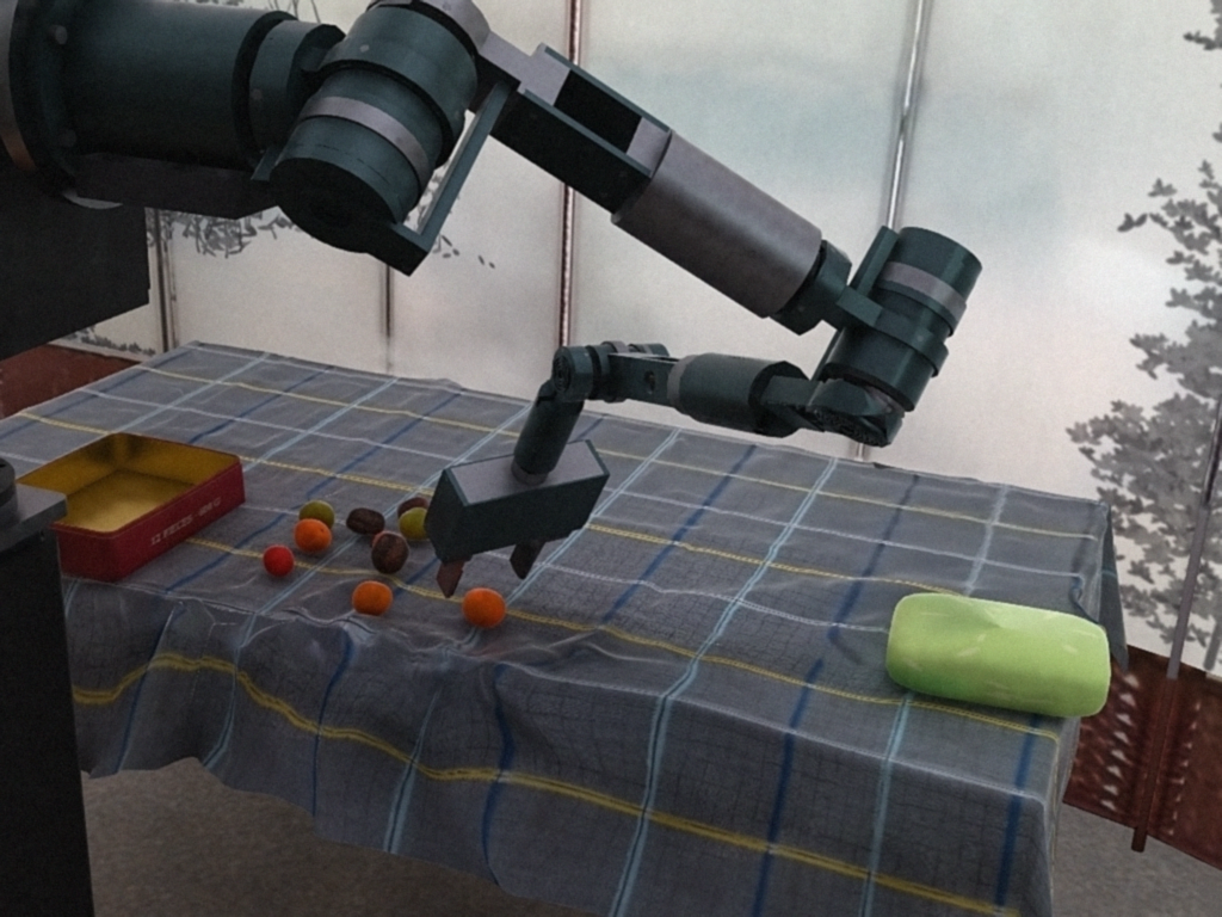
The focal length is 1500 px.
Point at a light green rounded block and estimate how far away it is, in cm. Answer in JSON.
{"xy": [1071, 683], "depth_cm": 132.1}
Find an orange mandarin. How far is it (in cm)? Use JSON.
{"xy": [489, 609], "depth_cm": 143.3}
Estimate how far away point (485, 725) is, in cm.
136.5
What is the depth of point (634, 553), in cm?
162.2
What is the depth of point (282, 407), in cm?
197.3
